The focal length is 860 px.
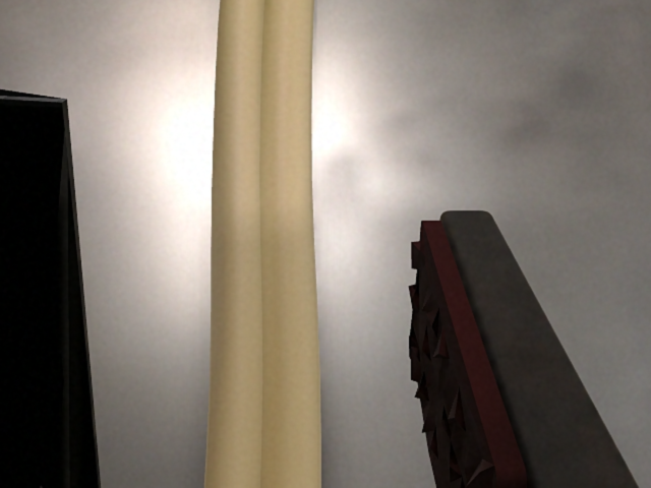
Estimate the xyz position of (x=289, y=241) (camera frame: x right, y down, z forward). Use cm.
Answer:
(-0.7, 0.0, 15.8)

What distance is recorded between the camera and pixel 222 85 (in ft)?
0.57

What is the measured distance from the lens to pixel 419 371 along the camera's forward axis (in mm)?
89

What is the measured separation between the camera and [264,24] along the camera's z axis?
7.10 inches

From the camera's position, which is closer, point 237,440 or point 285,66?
point 237,440

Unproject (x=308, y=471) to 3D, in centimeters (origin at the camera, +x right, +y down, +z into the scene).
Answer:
(-0.3, 3.7, 14.2)

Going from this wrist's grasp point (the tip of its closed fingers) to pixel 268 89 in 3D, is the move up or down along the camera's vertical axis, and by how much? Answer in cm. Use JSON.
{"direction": "up", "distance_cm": 3.6}

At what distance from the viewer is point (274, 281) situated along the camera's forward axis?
15.5cm

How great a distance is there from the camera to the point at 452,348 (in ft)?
0.23

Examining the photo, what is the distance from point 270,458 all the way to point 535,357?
3.30 inches

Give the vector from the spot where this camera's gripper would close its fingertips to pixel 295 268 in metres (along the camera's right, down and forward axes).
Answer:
(0.009, 0.000, 0.062)

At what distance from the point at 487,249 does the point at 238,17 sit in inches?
4.42

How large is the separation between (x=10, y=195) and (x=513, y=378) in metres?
0.05

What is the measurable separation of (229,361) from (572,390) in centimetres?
9.3

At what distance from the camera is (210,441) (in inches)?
5.70

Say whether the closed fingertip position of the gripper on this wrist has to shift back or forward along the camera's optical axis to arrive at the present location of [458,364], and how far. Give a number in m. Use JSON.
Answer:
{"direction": "back", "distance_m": 0.026}

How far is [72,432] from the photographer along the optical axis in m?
0.02

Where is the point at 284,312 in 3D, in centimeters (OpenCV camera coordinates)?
(-0.7, 1.2, 15.2)

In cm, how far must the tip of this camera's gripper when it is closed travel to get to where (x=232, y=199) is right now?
6.9

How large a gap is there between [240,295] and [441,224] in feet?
0.23

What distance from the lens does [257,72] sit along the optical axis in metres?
0.17

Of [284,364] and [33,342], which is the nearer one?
[33,342]

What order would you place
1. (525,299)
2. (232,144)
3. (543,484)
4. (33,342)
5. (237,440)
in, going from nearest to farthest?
(33,342), (543,484), (525,299), (237,440), (232,144)

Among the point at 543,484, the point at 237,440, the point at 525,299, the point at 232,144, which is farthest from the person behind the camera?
the point at 232,144

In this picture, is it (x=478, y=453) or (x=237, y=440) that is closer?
(x=478, y=453)

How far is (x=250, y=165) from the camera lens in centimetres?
16.5
